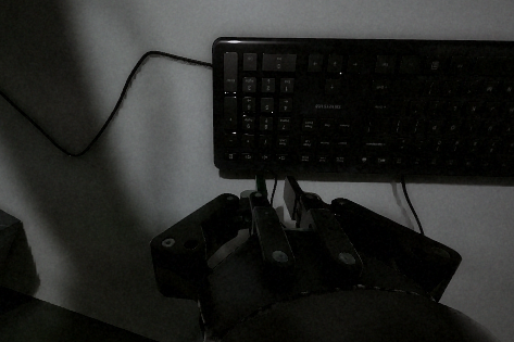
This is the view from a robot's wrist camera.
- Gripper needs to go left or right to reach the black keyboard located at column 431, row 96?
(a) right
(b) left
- a
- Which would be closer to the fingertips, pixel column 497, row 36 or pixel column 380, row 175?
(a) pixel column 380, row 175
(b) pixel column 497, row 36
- a
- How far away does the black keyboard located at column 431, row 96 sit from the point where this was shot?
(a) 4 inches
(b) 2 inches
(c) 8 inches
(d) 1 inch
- c
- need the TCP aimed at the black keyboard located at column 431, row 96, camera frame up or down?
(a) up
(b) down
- a
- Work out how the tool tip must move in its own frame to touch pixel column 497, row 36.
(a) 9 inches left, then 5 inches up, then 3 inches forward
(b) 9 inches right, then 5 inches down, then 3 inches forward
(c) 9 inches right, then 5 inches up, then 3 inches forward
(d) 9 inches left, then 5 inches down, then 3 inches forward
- c
